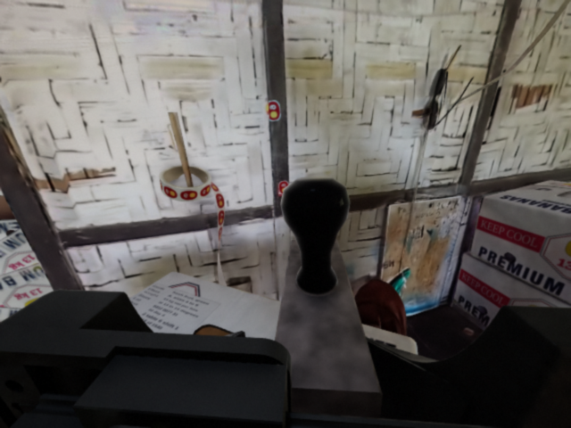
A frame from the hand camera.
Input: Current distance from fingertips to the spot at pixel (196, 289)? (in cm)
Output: 21.3 cm.
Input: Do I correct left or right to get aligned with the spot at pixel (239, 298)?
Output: Left.
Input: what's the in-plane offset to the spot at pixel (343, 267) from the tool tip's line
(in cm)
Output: 2.6 cm to the right and 4.5 cm up.
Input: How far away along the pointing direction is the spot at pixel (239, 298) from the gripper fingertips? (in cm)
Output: 11.7 cm.
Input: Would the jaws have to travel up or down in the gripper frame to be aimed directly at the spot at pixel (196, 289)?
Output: Down.
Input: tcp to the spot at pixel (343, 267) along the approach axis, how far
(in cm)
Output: 1.8 cm.
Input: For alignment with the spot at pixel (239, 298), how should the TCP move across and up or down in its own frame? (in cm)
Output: 7.9 cm to the left and 7.4 cm down.
